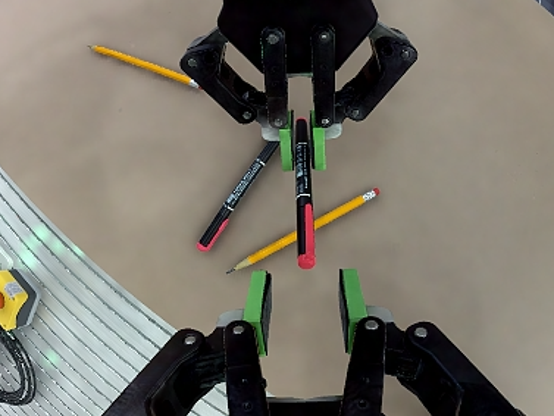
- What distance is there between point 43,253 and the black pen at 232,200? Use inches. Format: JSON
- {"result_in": 16.0}
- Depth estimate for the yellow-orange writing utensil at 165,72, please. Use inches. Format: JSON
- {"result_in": 12.9}
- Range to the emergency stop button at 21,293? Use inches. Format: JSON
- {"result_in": 16.8}
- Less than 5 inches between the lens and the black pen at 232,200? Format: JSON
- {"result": false}
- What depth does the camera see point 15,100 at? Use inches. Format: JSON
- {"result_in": 14.0}
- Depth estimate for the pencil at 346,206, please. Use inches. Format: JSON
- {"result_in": 11.9}
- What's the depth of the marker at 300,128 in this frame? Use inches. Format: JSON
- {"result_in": 10.0}
